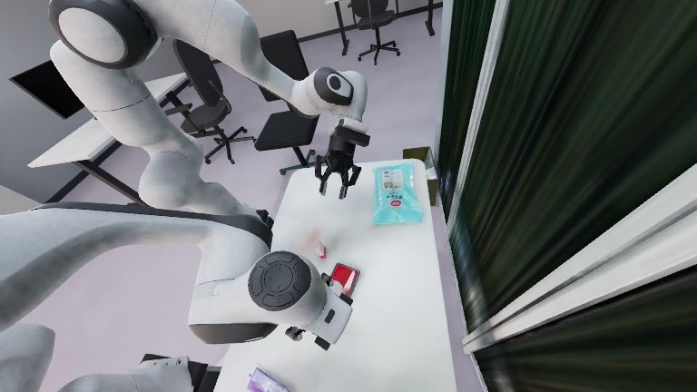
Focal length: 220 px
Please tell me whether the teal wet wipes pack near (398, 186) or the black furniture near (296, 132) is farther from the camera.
Checking the teal wet wipes pack near (398, 186) against the black furniture near (296, 132), the farther from the camera turns out to be the black furniture.
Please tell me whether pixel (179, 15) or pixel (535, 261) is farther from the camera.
Checking pixel (179, 15) against pixel (535, 261), the farther from the camera turns out to be pixel (535, 261).
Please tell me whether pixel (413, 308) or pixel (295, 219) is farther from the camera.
Checking pixel (413, 308) against pixel (295, 219), the farther from the camera turns out to be pixel (295, 219).
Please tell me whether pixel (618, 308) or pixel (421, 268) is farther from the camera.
Checking pixel (618, 308) against pixel (421, 268), the farther from the camera turns out to be pixel (421, 268).
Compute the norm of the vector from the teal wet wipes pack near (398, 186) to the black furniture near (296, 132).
The vector from the teal wet wipes pack near (398, 186) to the black furniture near (296, 132) has a length of 1003 millimeters.
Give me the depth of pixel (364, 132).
Looking through the camera, pixel (364, 132) is about 561 millimeters away.
